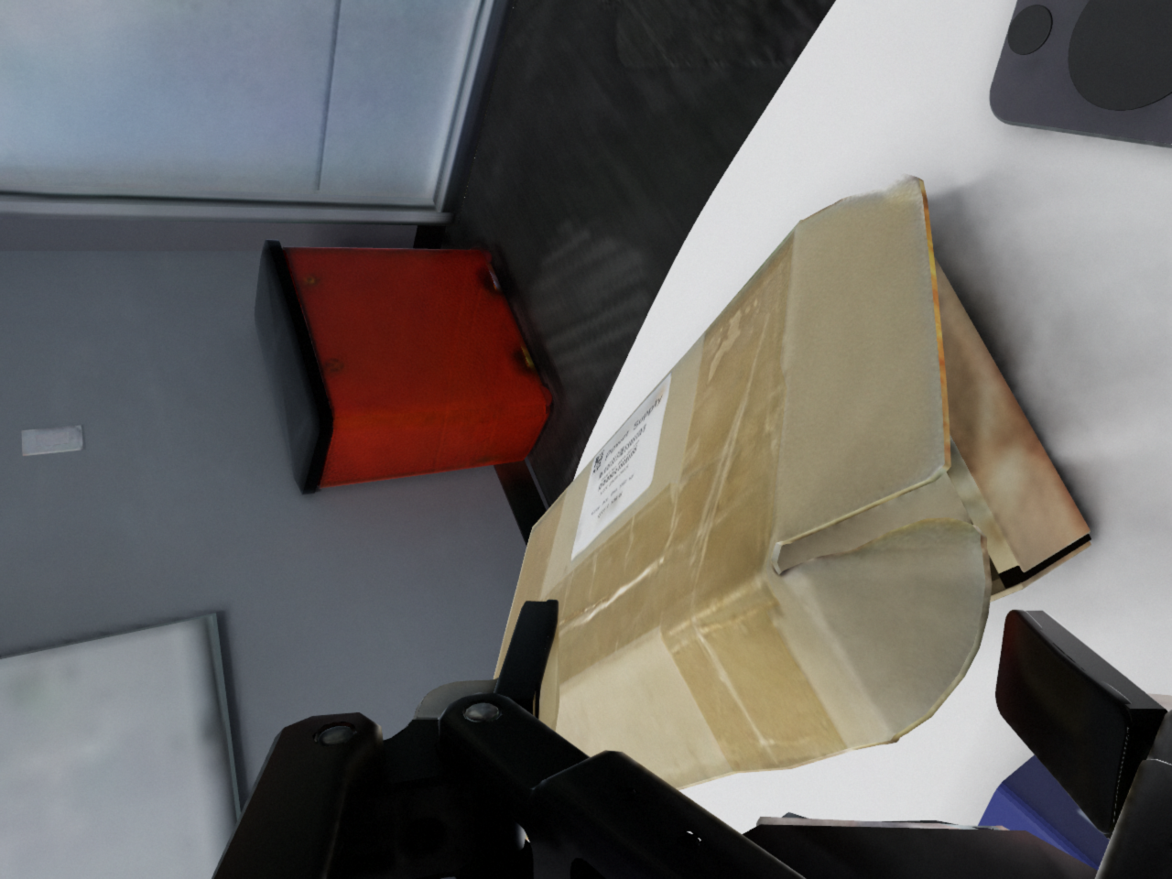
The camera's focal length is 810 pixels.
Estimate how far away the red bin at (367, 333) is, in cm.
213.1
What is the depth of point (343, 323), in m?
2.026
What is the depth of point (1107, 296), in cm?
21.6
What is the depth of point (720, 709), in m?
0.209
